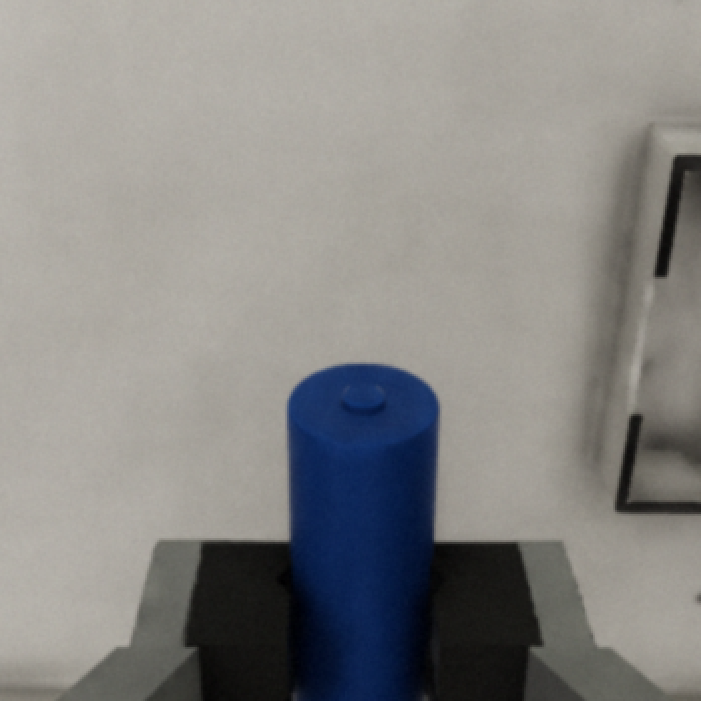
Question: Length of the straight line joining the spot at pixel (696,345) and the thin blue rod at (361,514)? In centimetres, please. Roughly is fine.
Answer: ~8 cm.

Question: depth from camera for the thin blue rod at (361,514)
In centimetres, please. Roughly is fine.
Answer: ~10 cm.

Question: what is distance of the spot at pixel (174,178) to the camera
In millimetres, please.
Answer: ~140 mm.

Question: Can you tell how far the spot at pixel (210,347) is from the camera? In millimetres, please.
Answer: ~153 mm.

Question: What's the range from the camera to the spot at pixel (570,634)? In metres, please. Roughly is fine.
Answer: ~0.10 m.

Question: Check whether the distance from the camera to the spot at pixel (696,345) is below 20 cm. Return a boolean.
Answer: True

